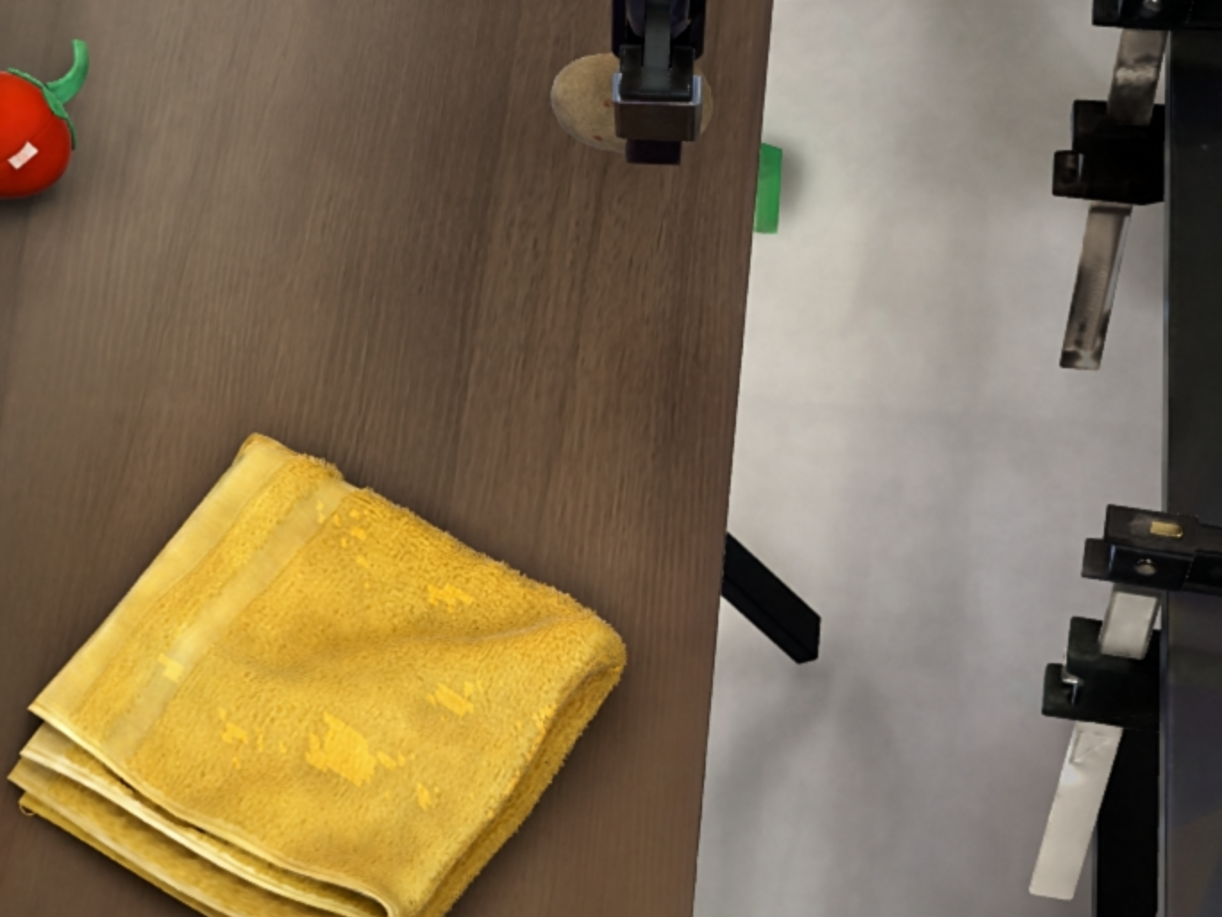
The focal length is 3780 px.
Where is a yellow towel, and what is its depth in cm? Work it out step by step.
Pixel: (308, 760)
Opposite edges: (121, 602), (518, 831)
Size in the image = √((518 − 121)² + (831 − 602)²) = 458 px
Physical size ≈ 17.5 cm
Distance from the camera = focal length × physical size ÷ size in the image = 3780 × 17.5 ÷ 458 = 144.4 cm
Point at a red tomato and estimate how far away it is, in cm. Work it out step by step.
Pixel: (4, 154)
Opposite edges: (4, 71), (44, 191)
Size in the image = √((44 − 4)² + (191 − 71)²) = 126 px
Physical size ≈ 5.0 cm
Distance from the camera = focal length × physical size ÷ size in the image = 3780 × 5.0 ÷ 126 = 150.0 cm
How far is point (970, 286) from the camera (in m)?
2.40
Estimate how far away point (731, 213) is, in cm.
154.2
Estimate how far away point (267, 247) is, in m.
1.53
